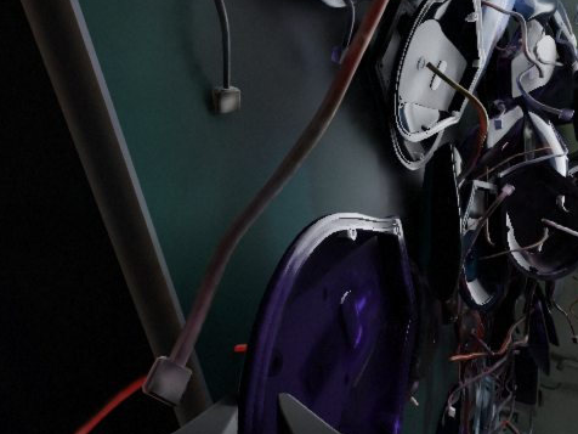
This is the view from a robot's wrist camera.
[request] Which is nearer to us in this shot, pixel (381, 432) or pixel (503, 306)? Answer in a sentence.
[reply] It looks like pixel (381, 432) is nearer.
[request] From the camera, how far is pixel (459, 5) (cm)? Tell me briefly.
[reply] Roughly 22.2 centimeters from the viewpoint.
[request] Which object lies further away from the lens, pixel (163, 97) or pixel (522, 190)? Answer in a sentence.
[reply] Pixel (522, 190) is further.
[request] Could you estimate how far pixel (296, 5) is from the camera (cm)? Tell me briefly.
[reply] Maybe 15.7 centimeters.
